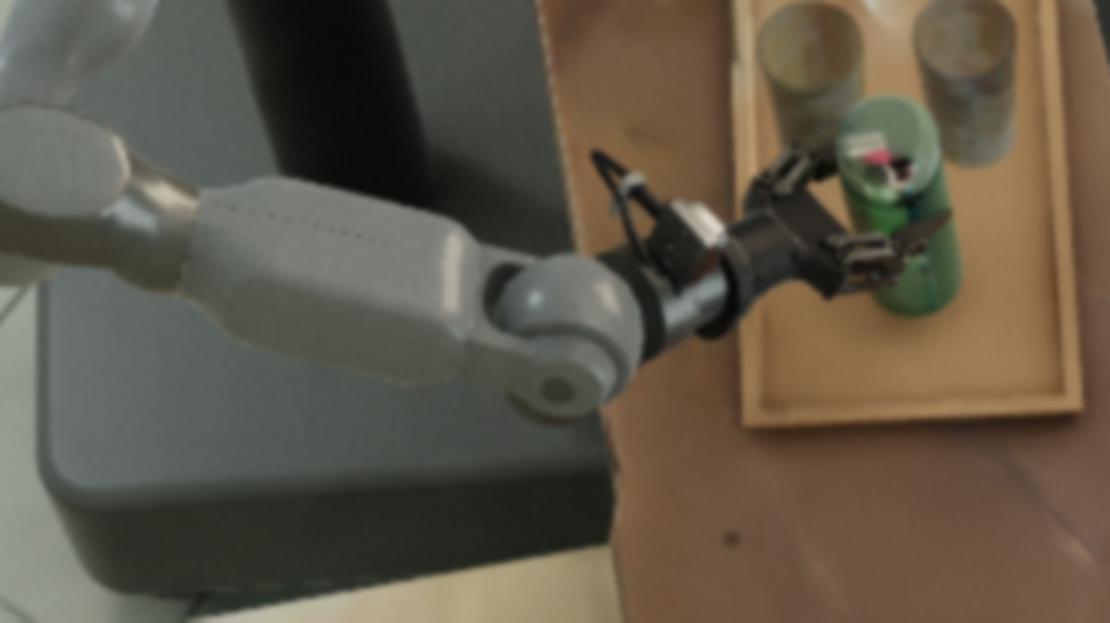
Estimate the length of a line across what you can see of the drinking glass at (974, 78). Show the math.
Real span: about 6.2 cm
Edge pixels: (921, 78), (1014, 78)
Span in the image = 1014 - 921 = 93 px
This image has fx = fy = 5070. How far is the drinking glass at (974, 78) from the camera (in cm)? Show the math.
Distance = focal length * real span / span in the image = 5070 * 6.2 / 93 = 338.0 cm
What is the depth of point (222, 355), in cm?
432.4
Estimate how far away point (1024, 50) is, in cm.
356.4
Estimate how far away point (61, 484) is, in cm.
429.4
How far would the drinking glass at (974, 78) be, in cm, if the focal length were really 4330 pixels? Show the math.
Distance = focal length * real span / span in the image = 4330 * 6.2 / 93 = 288.7 cm
